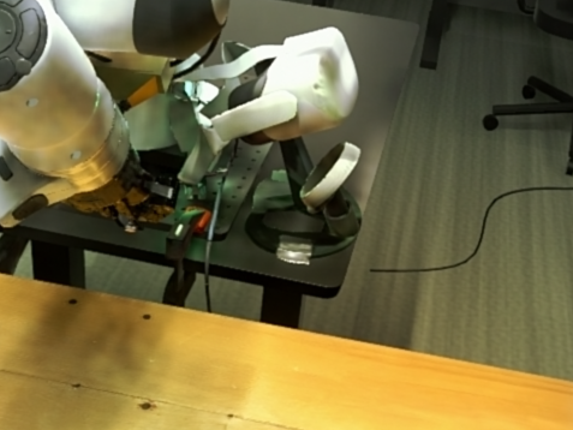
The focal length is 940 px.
**please estimate depth for the white vr headset near x=318, y=71
Measure in millimetres.**
1039 mm, roughly.

**Depth estimate for the white curved band near x=348, y=154, please. Measure in millimetres.**
1070 mm, roughly.

**Distance, the white curved band near x=348, y=154 to the white vr headset near x=318, y=71 (millimetres)?**
About 100 mm apart.

**depth from camera for the spot at pixel x=58, y=65
Measure in millimetres.**
Roughly 628 mm.

**Give the 3D distance separating the spot at pixel x=55, y=332 and the spot at pixel x=212, y=141. Measure in millimetres.**
Estimated: 282 mm.

**Estimate the distance that separates the spot at pixel x=77, y=73 and the spot at pixel x=387, y=333. Measure in millimetres.**
About 1799 mm, straight-line.

**i need the depth for the spot at pixel x=387, y=333
Measure in millimetres.**
The depth is 2362 mm.

**Of the two, the spot at pixel x=77, y=73 and the spot at pixel x=162, y=314, which is closest to the camera?**
The nearer one is the spot at pixel x=77, y=73.

